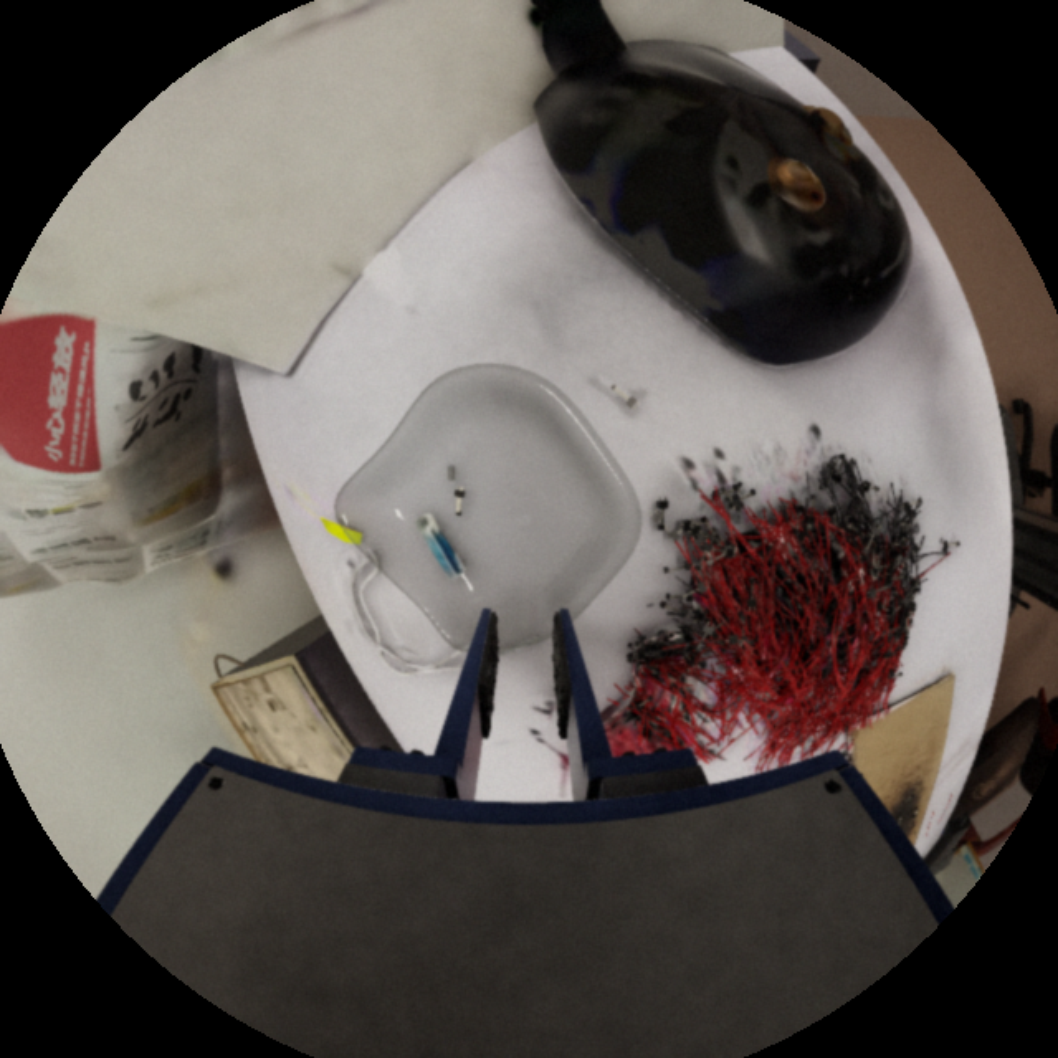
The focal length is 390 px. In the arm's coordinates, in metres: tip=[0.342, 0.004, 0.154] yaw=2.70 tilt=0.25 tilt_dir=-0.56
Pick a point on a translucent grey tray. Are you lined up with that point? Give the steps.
Translucent grey tray: at (574, 539)
Going straight down, the gripper lands at: (556, 577)
Gap right in the picture ≈ 0.009 m
Gap up in the picture ≈ 0.023 m
Picture right, in the arm's axes = (cos(yaw), sin(yaw)) = (cos(2.70), sin(2.70)) = (-0.904, 0.427)
Picture up, in the arm's axes = (-sin(yaw), cos(yaw)) = (-0.427, -0.904)
Move = gap right × picture right + gap up × picture up = 0.009 × (-0.904, 0.427) + 0.023 × (-0.427, -0.904) = (-0.018, -0.017) m
Goal = tip + move = (0.342, 0.004) + (-0.018, -0.017) = (0.324, -0.013) m
Length of the move = √((-0.018)² + (-0.017)²) = 0.025 m
Lined up (within 0.02 m)? 0.025 ≥ 0.02, so no
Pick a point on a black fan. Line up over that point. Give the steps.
Black fan: at (736, 187)
Going straight down, the gripper lands at: (556, 577)
Gap right in the picture ≈ 0.095 m
Gap up in the picture ≈ 0.212 m
Picture right, in the arm's axes = (cos(yaw), sin(yaw)) = (cos(2.70), sin(2.70)) = (-0.904, 0.427)
Picture up, in the arm's axes = (-sin(yaw), cos(yaw)) = (-0.427, -0.904)
Move = gap right × picture right + gap up × picture up = 0.095 × (-0.904, 0.427) + 0.212 × (-0.427, -0.904) = (-0.176, -0.151) m
Goal = tip + move = (0.342, 0.004) + (-0.176, -0.151) = (0.166, -0.147) m
Length of the move = √((-0.176)² + (-0.151)²) = 0.232 m
Lined up before moving (within 0.02 m)? 0.232 ≥ 0.02, so no
